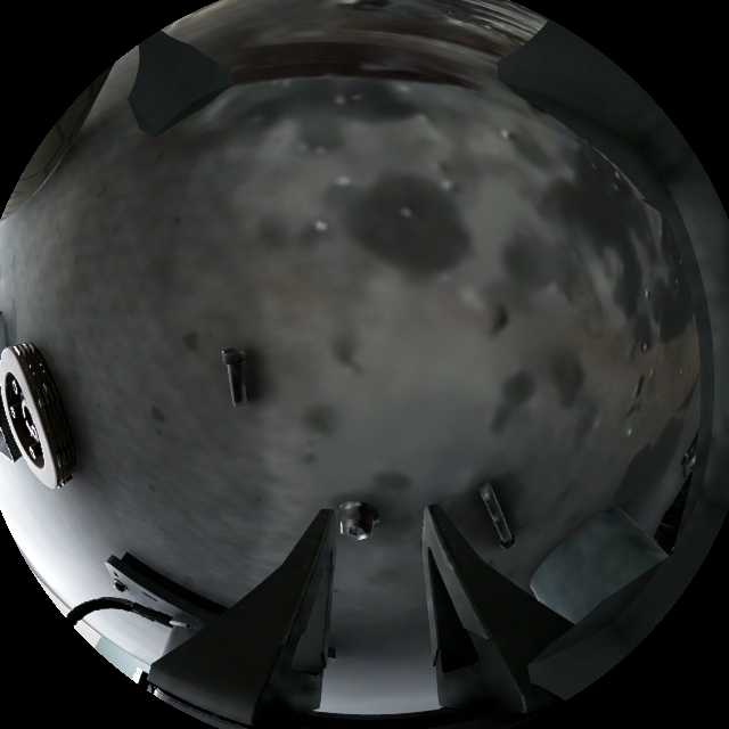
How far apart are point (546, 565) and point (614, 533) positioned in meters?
0.053

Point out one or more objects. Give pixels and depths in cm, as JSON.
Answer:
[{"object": "round metal disc", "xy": [68, 441], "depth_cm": 9.1}, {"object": "small nut", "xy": [361, 524], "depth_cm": 9.6}]

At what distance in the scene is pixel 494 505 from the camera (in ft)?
0.329

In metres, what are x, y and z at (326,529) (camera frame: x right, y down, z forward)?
(-0.012, 0.051, 0.073)

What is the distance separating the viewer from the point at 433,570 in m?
0.071

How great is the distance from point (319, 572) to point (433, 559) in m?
0.041

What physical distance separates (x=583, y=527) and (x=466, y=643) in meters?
0.136

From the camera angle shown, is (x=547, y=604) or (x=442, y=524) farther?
(x=547, y=604)

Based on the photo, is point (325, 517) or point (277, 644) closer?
point (277, 644)

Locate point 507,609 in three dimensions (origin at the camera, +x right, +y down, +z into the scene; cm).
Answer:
(2.9, 5.0, 3.3)

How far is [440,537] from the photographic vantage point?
0.066 meters

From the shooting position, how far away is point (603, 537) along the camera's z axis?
0.100m

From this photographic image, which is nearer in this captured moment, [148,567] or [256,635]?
[256,635]

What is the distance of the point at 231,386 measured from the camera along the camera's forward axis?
8.5cm

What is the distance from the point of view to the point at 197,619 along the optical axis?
106mm

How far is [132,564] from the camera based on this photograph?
11.5cm

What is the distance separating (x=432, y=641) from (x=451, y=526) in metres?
0.046

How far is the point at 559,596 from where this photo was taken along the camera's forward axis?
9.4 centimetres
